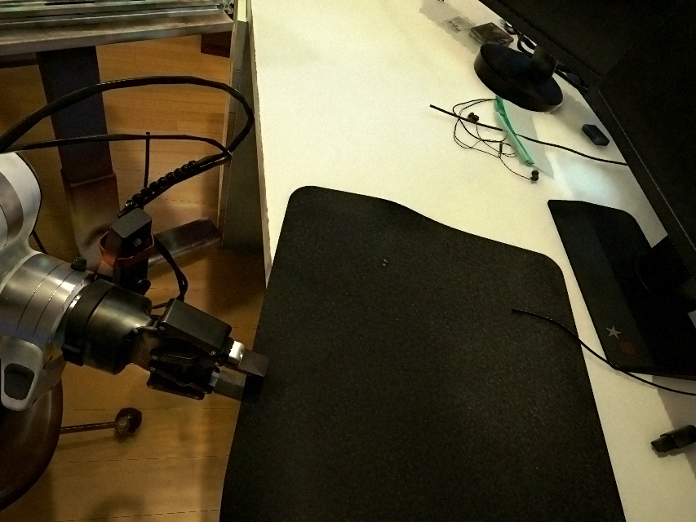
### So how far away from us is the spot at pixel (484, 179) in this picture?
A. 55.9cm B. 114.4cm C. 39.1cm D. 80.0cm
D

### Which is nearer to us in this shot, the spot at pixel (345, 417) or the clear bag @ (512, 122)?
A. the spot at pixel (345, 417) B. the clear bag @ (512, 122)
A

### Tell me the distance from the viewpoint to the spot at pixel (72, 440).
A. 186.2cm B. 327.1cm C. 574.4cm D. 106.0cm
D

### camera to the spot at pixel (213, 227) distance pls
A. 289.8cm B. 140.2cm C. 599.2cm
B

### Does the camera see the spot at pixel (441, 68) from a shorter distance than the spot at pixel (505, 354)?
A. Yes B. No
B

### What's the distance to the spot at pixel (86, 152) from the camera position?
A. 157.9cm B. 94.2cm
B

